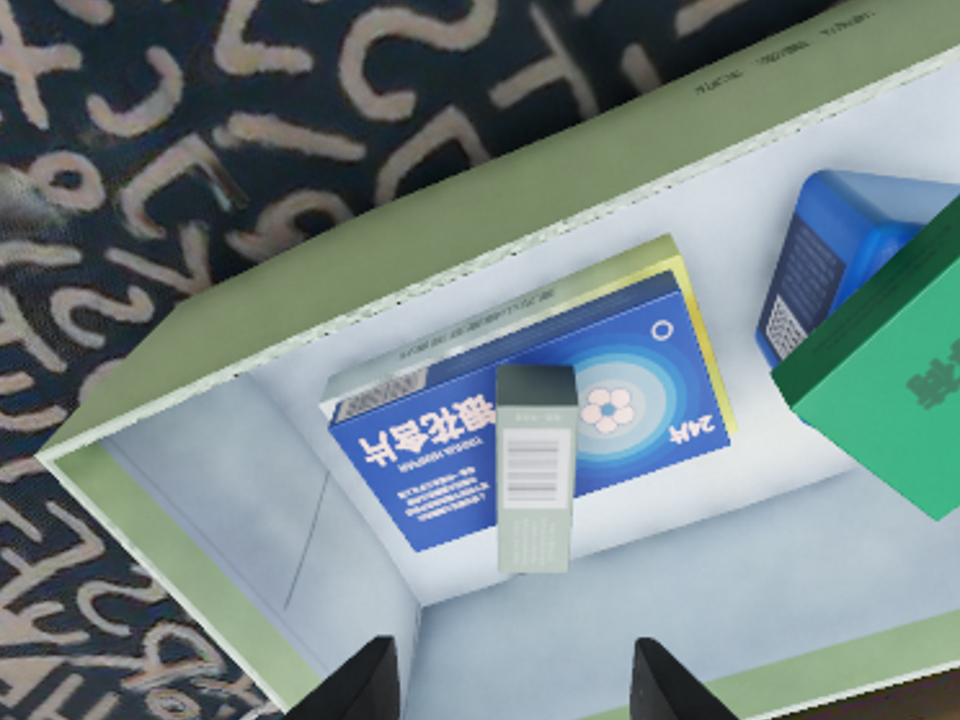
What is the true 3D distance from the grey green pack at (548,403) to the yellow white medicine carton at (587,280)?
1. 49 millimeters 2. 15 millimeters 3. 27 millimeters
1.
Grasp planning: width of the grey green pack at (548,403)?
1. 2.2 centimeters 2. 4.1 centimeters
1.
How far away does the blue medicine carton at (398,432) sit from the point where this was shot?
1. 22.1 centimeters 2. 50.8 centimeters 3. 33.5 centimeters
1.
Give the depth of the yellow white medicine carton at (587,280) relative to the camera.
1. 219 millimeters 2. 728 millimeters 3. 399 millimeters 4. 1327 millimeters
1.
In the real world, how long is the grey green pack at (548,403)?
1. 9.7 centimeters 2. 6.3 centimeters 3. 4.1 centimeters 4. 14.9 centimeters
2.
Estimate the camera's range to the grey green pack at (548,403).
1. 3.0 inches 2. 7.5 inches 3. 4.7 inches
2.
